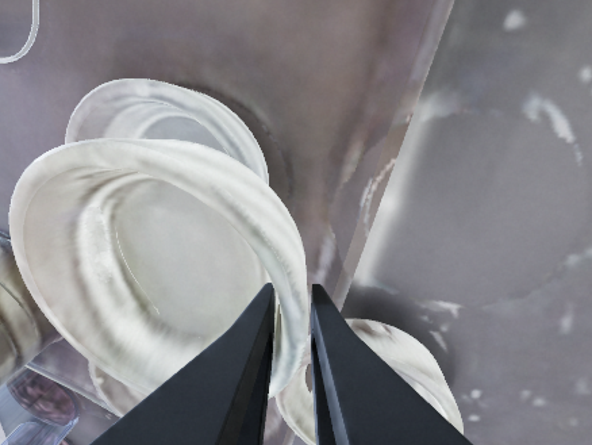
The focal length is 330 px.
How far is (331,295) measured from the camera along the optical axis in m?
0.183

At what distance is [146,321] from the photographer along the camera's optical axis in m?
0.145

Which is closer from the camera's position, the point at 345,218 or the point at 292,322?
the point at 292,322

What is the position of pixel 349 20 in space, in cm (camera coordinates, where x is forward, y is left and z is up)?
(12.5, -2.2, 8.2)

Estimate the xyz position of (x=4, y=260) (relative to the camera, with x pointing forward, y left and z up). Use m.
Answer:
(0.255, 0.215, -0.026)

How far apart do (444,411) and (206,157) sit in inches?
6.86

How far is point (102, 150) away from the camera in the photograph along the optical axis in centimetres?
8.5

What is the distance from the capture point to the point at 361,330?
0.188 metres

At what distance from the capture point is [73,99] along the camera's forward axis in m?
0.183

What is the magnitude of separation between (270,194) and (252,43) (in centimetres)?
8.0

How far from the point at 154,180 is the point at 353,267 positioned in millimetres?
102

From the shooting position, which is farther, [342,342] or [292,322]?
[292,322]

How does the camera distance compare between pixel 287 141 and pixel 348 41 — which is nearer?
pixel 348 41

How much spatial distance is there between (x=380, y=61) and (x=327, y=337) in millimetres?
109

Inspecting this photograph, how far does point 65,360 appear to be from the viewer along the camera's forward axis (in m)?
0.322

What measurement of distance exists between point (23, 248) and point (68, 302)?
0.027 meters

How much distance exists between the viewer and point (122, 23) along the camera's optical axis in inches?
6.04

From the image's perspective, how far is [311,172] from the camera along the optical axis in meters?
0.164

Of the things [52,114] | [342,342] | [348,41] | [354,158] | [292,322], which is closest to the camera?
[342,342]

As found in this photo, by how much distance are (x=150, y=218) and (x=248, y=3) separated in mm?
98

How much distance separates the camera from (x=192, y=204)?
0.388ft

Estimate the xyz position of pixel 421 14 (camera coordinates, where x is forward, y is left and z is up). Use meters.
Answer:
(0.109, -0.045, 0.075)

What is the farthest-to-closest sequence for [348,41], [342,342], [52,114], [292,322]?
[52,114] > [348,41] > [292,322] > [342,342]
